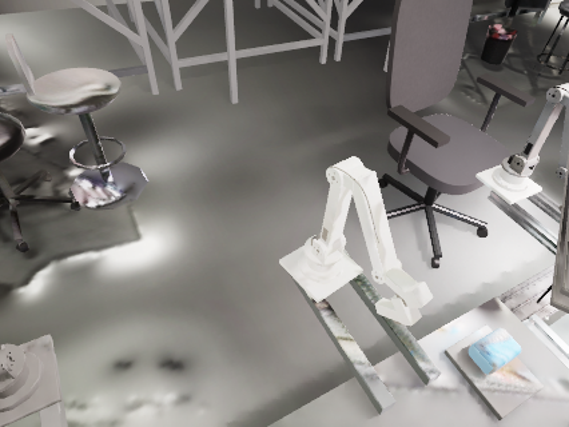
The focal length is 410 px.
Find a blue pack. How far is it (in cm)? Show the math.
Position in the image: (502, 343)
Edge pixels: (476, 363), (512, 337)
Span in the image = √((512 - 476)² + (363 - 337)²) = 44 px
True span ≈ 9.0 cm
Depth = focal length · true span / span in the image = 410 · 9.0 / 44 = 83.9 cm
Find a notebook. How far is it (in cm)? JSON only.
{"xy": [498, 392], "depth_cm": 77.4}
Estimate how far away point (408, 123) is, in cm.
156.6
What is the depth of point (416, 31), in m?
1.63
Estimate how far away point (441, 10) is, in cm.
165.9
